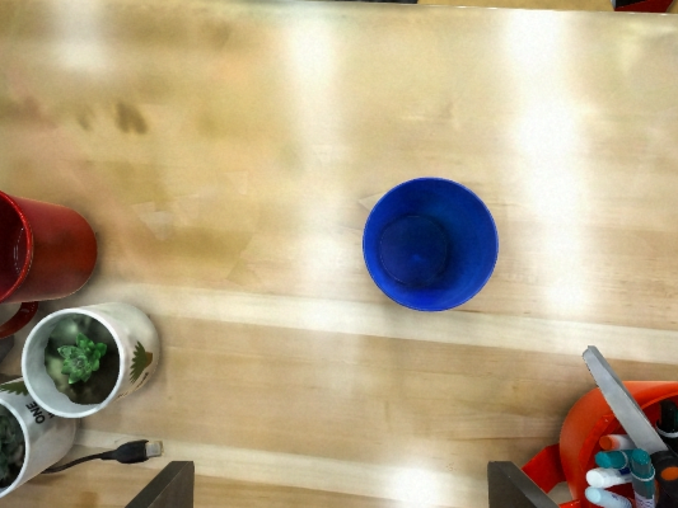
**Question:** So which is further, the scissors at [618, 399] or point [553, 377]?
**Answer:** point [553, 377]

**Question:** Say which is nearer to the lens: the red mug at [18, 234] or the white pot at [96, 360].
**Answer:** the white pot

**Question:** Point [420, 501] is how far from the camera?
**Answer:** about 33.7 centimeters

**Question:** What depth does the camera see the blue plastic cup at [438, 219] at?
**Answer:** about 33.0 centimeters

